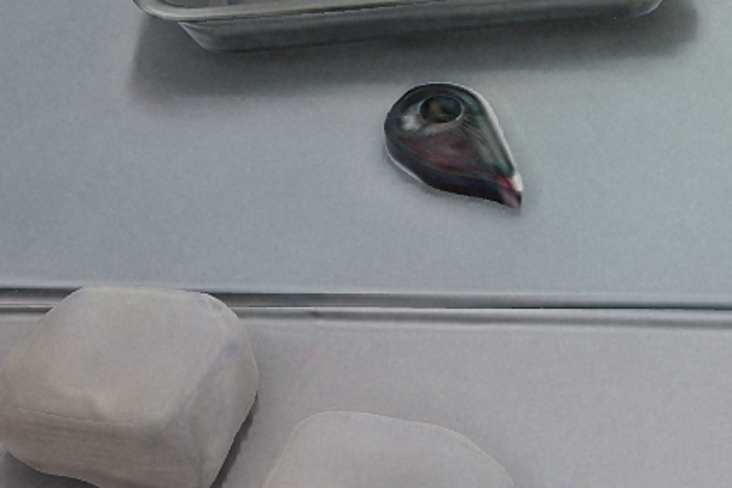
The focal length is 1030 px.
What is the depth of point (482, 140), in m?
0.492
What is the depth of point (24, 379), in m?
0.357
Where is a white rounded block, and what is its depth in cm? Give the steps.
Position in the image: (166, 424)
Endpoints: (12, 348), (244, 419)
Apparent size = sqrt((244 - 12)**2 + (419 - 348)**2) = 243 px
True size ~ 8.5 cm
Depth = focal length * true size / apparent size = 1030 * 8.5 / 243 = 36.0 cm
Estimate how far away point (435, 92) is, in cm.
52.0
